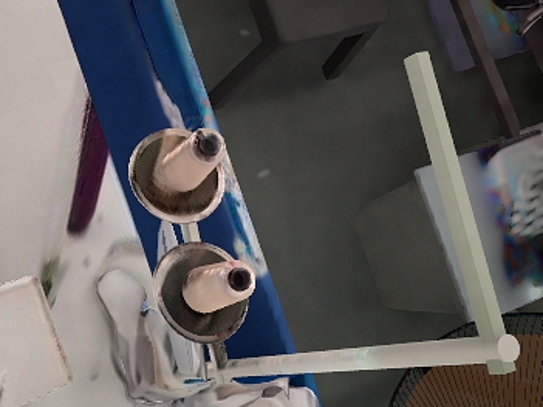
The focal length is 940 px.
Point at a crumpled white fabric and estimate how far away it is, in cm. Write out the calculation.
Location: (127, 293)
Edges: (97, 283), (176, 398)
Apparent span = sqrt((176 - 97)**2 + (398 - 283)**2) = 140 px
Physical span ~ 18.3 cm
Distance = focal length * physical span / apparent span = 940 * 18.3 / 140 = 122.9 cm
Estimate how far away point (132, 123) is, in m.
1.526
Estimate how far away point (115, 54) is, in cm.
152.9
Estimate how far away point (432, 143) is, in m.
0.681
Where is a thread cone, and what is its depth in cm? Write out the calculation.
Location: (225, 282)
Edges: (211, 264), (226, 306)
Apparent span = sqrt((226 - 211)**2 + (306 - 264)**2) = 45 px
Physical span ~ 4.7 cm
Distance = focal length * physical span / apparent span = 940 * 4.7 / 45 = 98.2 cm
